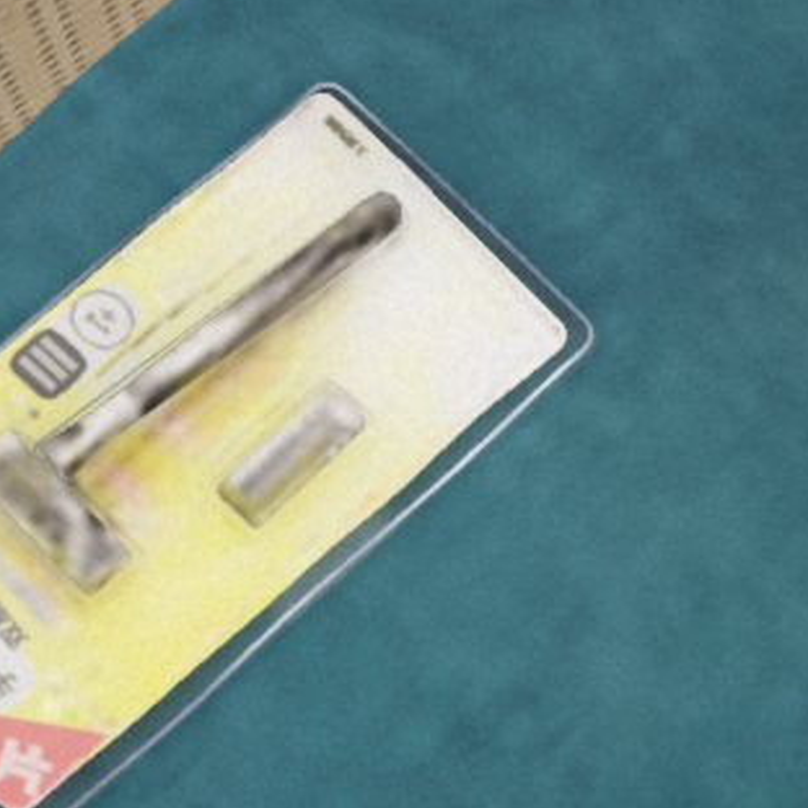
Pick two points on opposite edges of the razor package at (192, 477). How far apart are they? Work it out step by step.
True size ≈ 10.3 cm
Edges: (41, 306), (309, 608)
Size in pixels = √((309 - 41)² + (608 - 306)²) = 404 px
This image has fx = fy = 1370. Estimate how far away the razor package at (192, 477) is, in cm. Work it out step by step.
Depth = focal length · true size / size in pixels = 1370 · 10.3 / 404 = 34.9 cm
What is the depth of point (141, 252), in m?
0.35
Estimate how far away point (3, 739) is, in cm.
32.7
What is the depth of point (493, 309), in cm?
36.0
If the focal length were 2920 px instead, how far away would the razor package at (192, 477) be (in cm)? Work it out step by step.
Depth = focal length · true size / size in pixels = 2920 · 10.3 / 404 = 74.4 cm
